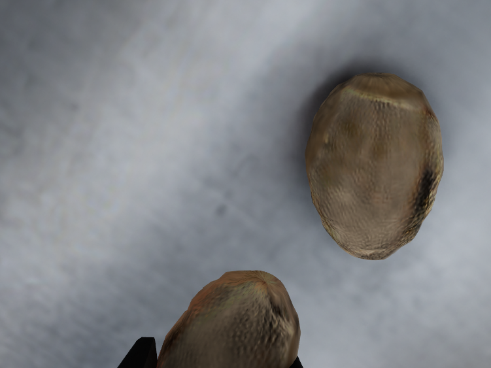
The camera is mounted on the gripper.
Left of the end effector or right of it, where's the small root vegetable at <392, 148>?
right

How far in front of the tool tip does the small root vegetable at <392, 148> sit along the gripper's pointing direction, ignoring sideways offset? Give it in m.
about 0.038 meters

